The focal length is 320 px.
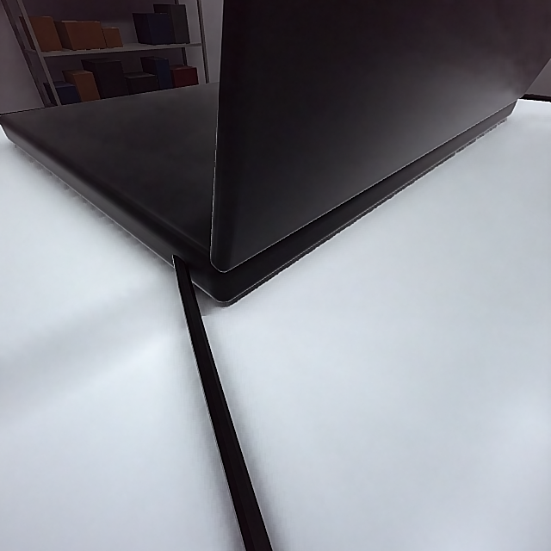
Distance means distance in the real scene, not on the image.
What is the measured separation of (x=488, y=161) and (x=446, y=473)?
0.23 m

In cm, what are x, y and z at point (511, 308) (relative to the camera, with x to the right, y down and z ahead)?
(8.7, 1.2, 11.7)

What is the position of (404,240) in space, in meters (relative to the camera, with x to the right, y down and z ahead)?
(0.061, -0.017, 0.150)

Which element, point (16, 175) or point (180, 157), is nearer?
point (180, 157)

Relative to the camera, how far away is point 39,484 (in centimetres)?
7.2

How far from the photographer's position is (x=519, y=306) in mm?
118

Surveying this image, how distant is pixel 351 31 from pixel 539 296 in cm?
11.7

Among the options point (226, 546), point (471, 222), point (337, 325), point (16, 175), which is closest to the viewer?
point (226, 546)

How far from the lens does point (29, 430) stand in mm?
81

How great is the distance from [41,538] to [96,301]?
0.231 feet

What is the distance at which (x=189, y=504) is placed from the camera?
0.229 ft

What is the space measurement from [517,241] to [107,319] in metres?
0.18

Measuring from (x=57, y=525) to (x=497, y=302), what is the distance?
5.74 inches

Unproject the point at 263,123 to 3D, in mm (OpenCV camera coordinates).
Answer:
(-3, -33, 69)

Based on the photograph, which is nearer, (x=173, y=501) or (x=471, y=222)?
(x=173, y=501)

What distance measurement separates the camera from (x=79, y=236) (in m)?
0.15

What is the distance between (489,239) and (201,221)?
13.4cm

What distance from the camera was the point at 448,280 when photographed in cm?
12.9

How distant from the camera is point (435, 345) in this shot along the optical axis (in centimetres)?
10.4

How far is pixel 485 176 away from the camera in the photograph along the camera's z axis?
0.21m

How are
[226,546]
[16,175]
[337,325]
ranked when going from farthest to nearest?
1. [16,175]
2. [337,325]
3. [226,546]

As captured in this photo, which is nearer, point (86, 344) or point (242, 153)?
point (242, 153)

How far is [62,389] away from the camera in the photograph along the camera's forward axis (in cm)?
9.0
